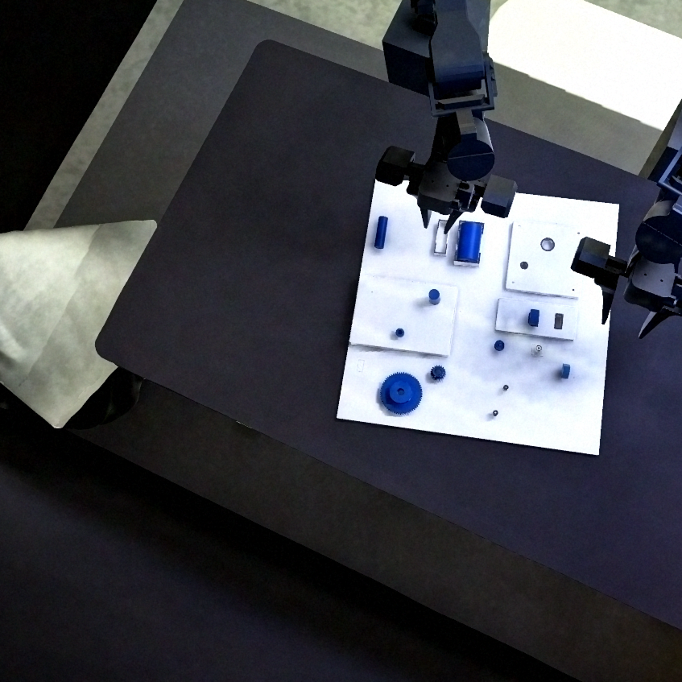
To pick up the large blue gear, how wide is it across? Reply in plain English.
The large blue gear is approximately 0.06 meters in width.
